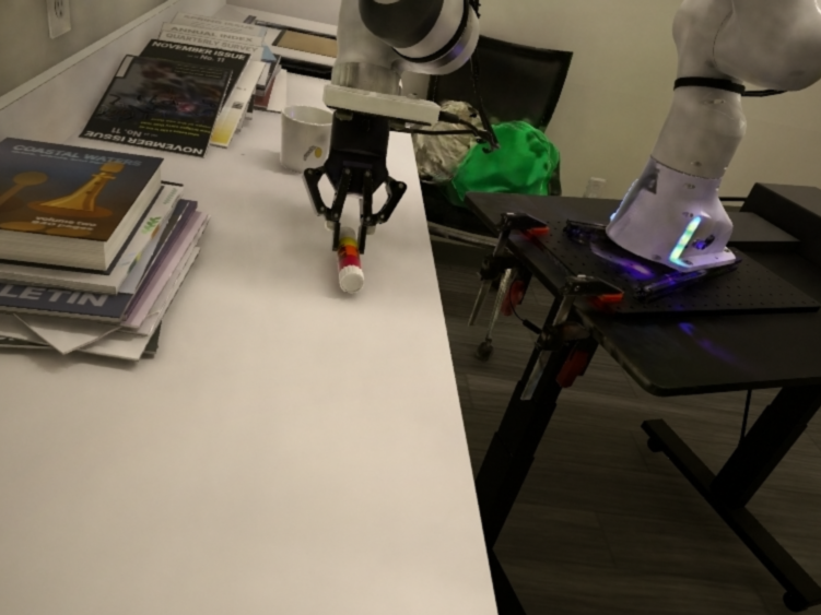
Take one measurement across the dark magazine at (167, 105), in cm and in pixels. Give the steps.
True size ≈ 19.8 cm
Edge pixels: (104, 94), (218, 114)
Size in the image = √((218 − 104)² + (114 − 94)²) = 116 px
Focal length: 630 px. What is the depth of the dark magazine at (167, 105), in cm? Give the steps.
Distance = focal length × true size / size in the image = 630 × 19.8 / 116 = 107.5 cm
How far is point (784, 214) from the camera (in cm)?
134.6
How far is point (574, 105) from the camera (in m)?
2.348
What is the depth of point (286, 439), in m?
0.556
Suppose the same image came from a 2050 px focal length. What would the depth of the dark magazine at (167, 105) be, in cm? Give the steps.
Distance = focal length × true size / size in the image = 2050 × 19.8 / 116 = 349.9 cm
